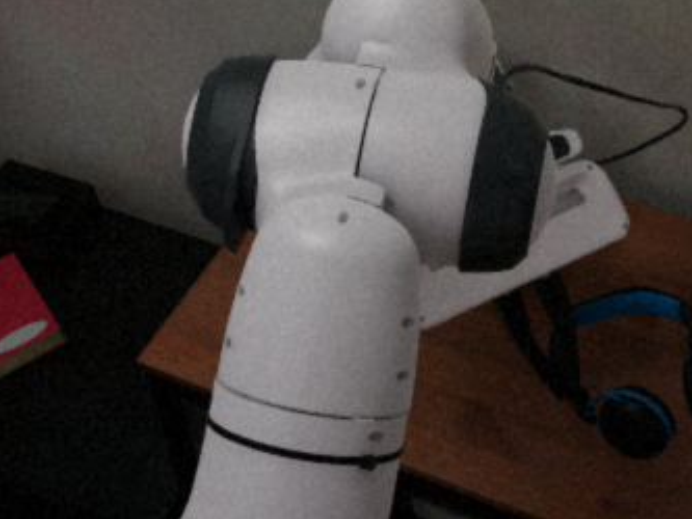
Along the viewing direction, how far away is the spot at (327, 125)? Round it. Write numbers in words. One hundred nineteen centimetres.
Give the depth of the spot at (576, 202) relative to the camera. Round it. Write numbers in words. One hundred seventy-one centimetres.
What's the camera's distance to the spot at (690, 501)? Round it. Write numbers in words. One hundred seventy-two centimetres.
How far is the spot at (21, 410) from the spot at (213, 461)? Round it. Write numbers in words. One hundred fourteen centimetres.
Is it the case that the spot at (213, 461) lies farther from the camera than the spot at (167, 63)? Answer yes or no. No.
Is the spot at (21, 410) nearer to the point the photo was taken from than the spot at (576, 420)? Answer yes or no. No.
